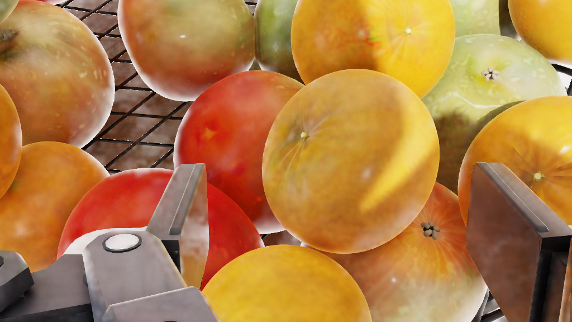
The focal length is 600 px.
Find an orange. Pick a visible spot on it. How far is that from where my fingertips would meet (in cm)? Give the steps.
Where the fingertips would meet: pixel (336, 196), depth ≈ 14.0 cm
Orange: pixel (373, 147), depth ≈ 15.0 cm
Ahead = object depth − fingertip depth = 15.0 − 14.0 = 1.0 cm
Right of the fingertips ≈ 1.0 cm
Down from the fingertips ≈ -1.2 cm
Straight-line distance = √(ahead² + right² + down²) = √(1.0² + 1.0² + (-1.2)²) = 1.9 cm
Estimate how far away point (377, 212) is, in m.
0.15
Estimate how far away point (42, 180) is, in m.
0.20
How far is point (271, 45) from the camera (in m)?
0.24
